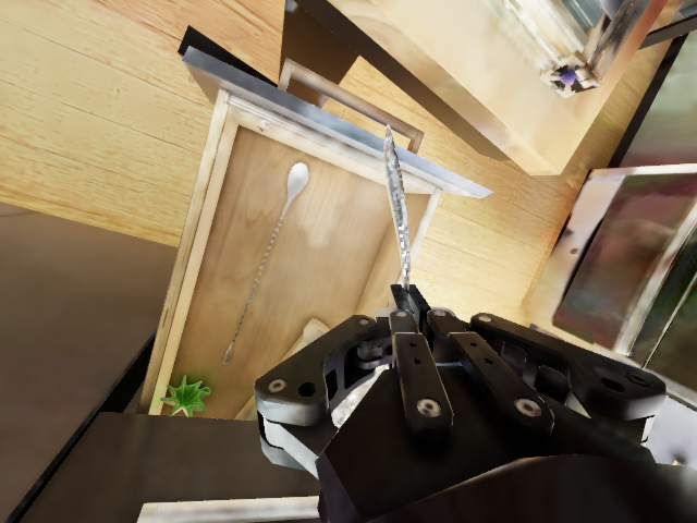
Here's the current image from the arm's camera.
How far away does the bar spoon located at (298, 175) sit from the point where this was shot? About 364 millimeters
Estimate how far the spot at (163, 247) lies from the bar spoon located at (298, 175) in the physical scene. About 597 millimeters
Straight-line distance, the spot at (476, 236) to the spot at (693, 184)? About 672 millimeters
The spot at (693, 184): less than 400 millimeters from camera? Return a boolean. False
